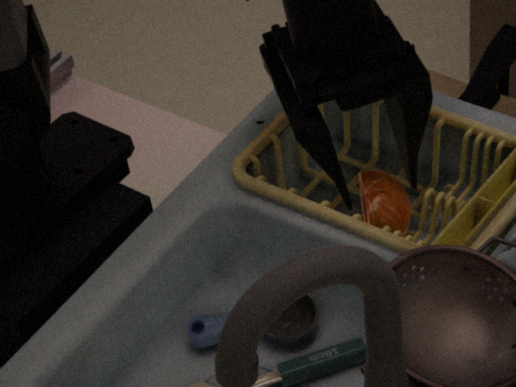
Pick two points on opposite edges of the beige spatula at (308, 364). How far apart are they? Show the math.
Physical size ≈ 1.5 cm
Edge pixels: (305, 354), (313, 377)
Size in the image = √((313 − 305)² + (377 − 354)²) = 24 px
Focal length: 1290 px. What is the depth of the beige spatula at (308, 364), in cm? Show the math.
Distance from the camera = focal length × physical size / size in the image = 1290 × 1.5 / 24 = 80.6 cm
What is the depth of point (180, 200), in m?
0.873
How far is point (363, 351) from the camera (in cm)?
82.7
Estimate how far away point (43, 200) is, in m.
0.903
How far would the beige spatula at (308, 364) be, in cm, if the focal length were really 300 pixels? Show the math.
Distance from the camera = focal length × physical size / size in the image = 300 × 1.5 / 24 = 18.8 cm
